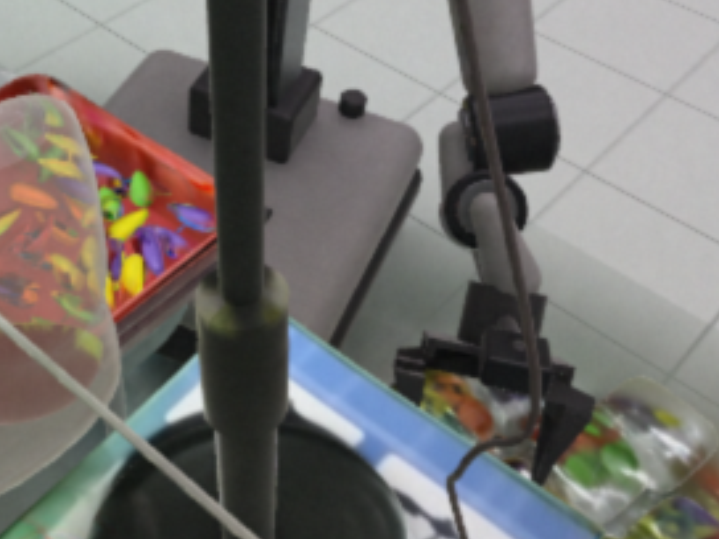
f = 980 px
The depth at the spot at [344, 165] is 141 cm.
The depth at the spot at [395, 30] is 199 cm.
The depth at the spot at [342, 217] is 134 cm.
The depth at the spot at [670, 191] is 177 cm.
